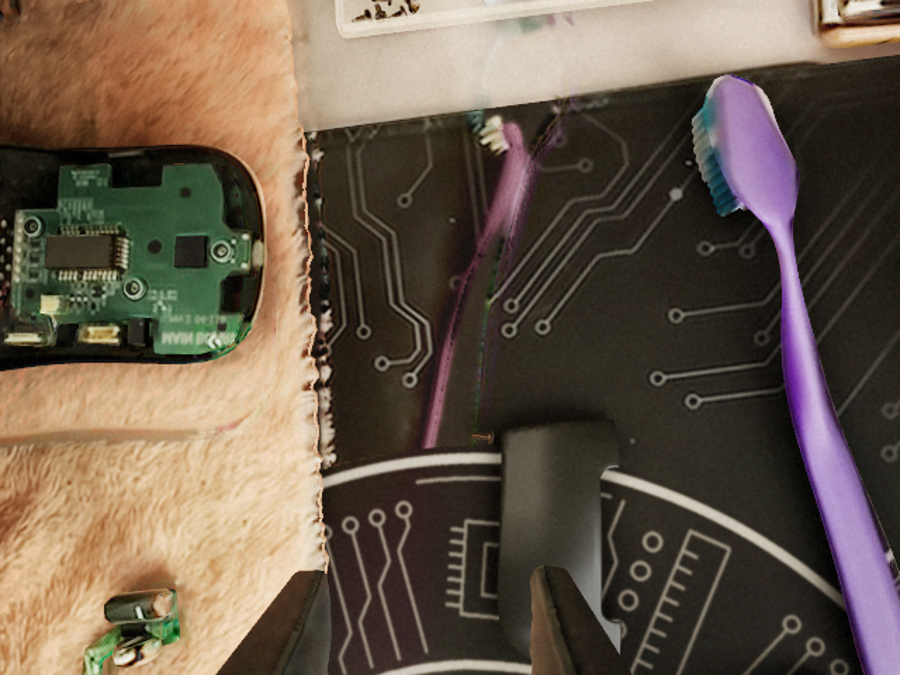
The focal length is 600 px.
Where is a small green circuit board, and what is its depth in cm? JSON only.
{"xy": [135, 616], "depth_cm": 13.7}
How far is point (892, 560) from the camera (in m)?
0.130
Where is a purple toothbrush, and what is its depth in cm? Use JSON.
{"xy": [750, 175], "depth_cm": 13.1}
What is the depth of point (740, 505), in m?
0.143
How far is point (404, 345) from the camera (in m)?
0.152
